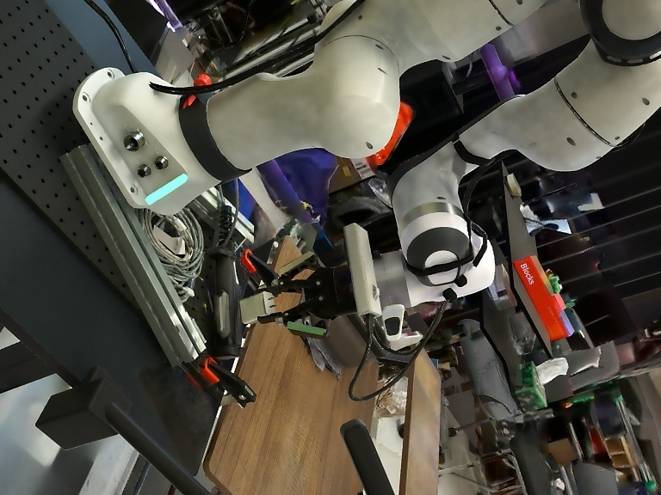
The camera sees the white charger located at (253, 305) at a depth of one hundred seven centimetres.
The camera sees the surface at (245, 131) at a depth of ninety centimetres.
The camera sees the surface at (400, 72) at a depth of ninety centimetres.
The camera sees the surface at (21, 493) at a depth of one hundred sixty centimetres.
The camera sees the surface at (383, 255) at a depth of one hundred five centimetres.
